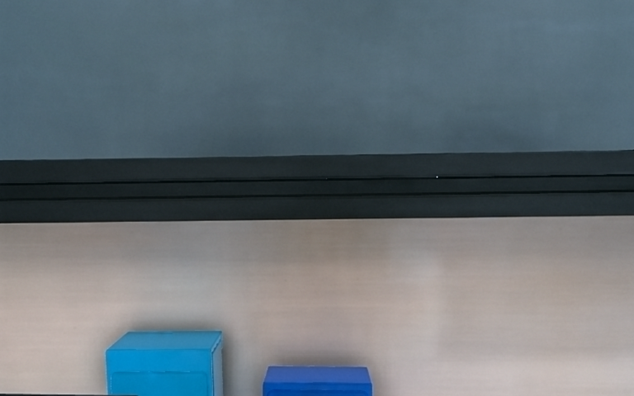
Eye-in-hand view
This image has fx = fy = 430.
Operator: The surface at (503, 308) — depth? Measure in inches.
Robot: I'd say 5.9 inches.
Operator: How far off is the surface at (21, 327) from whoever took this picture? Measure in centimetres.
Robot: 15.3 centimetres or so.
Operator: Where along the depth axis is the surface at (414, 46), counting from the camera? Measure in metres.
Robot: Maybe 0.976 metres.
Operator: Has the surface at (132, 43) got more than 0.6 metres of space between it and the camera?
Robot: Yep.
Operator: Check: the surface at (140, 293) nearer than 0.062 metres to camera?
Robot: Nope.
